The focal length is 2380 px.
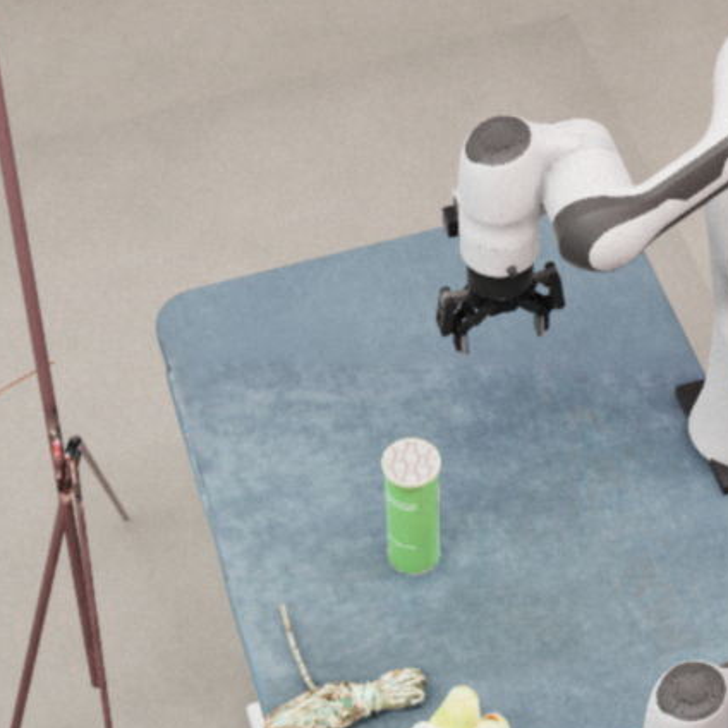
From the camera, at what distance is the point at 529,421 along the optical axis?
10.106ft

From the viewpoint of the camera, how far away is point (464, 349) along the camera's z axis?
275.7 centimetres

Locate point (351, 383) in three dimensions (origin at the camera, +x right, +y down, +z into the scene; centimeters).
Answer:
(-1.7, 2.6, 312.9)

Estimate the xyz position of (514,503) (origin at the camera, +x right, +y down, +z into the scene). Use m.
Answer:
(0.190, 0.177, 3.000)

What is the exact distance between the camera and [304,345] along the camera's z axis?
317.2cm

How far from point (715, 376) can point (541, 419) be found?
10.17 inches

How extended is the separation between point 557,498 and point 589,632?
0.663 feet

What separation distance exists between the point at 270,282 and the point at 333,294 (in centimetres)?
9.0

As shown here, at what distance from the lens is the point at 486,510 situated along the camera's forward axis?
299.5 cm

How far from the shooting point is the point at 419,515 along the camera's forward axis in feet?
9.320

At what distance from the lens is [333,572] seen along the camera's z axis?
115.95 inches

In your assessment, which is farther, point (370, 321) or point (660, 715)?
point (370, 321)

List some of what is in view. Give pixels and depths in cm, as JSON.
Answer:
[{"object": "green chips can", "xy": [412, 522], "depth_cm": 285.0}, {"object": "light stand", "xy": [35, 321], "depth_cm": 296.4}]

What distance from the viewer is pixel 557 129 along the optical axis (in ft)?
8.350

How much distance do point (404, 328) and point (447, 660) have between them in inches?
20.47

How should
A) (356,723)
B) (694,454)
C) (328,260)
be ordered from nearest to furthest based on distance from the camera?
1. (356,723)
2. (694,454)
3. (328,260)

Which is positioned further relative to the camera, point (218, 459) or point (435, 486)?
point (218, 459)

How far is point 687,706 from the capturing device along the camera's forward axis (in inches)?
94.93
